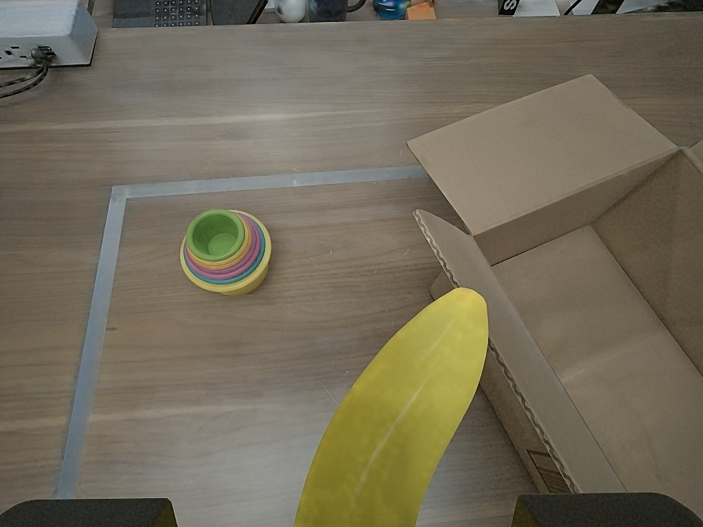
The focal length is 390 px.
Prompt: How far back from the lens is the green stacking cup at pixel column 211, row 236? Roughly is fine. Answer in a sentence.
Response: The green stacking cup at pixel column 211, row 236 lies at roughly 37 centimetres from the camera.

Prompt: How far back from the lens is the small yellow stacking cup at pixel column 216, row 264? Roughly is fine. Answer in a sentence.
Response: The small yellow stacking cup at pixel column 216, row 264 lies at roughly 34 centimetres from the camera.

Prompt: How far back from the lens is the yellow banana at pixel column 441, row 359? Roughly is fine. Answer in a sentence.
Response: The yellow banana at pixel column 441, row 359 lies at roughly 13 centimetres from the camera.

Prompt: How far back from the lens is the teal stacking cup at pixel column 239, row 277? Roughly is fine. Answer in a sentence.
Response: The teal stacking cup at pixel column 239, row 277 lies at roughly 36 centimetres from the camera.

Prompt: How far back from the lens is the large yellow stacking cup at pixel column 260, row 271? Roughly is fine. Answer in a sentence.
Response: The large yellow stacking cup at pixel column 260, row 271 lies at roughly 36 centimetres from the camera.

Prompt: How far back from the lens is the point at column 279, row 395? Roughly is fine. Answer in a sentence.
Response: The point at column 279, row 395 lies at roughly 37 centimetres from the camera.

